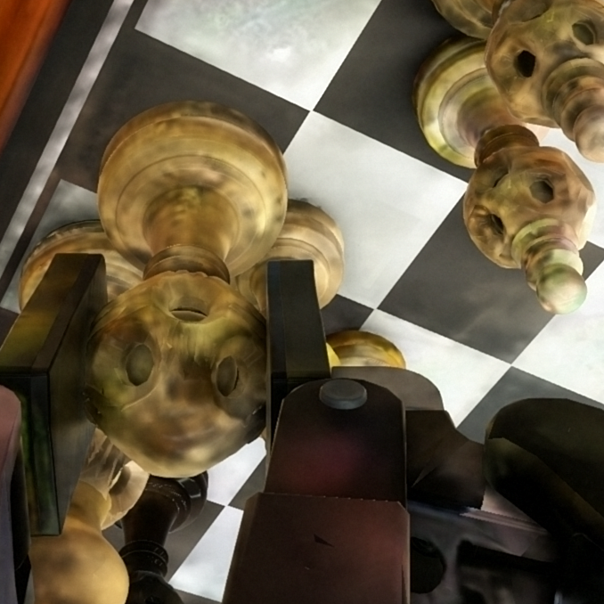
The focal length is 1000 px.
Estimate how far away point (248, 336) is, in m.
0.121
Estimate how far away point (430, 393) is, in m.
0.107
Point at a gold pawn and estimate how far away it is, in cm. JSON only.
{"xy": [510, 194], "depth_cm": 16.1}
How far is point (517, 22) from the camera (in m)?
0.148
